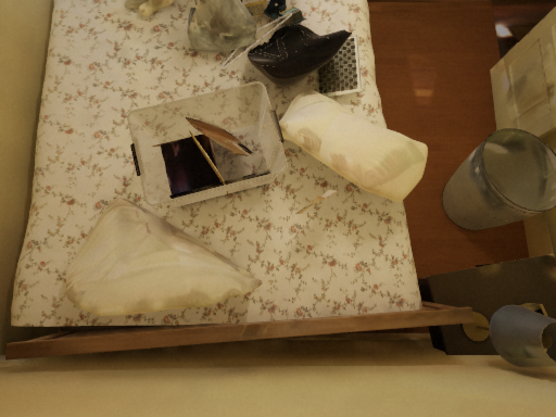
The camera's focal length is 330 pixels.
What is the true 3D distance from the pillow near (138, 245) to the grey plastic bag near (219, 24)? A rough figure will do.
3 feet
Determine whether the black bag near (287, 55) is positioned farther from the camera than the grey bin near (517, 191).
Nope
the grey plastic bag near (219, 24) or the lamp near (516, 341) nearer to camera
The lamp
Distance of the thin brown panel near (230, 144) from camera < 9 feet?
Yep
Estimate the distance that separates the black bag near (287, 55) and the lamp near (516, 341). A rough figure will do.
5 feet
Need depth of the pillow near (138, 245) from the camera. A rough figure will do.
4 feet
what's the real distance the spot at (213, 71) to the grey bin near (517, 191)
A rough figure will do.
7 feet
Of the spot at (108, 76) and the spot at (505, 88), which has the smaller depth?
The spot at (108, 76)
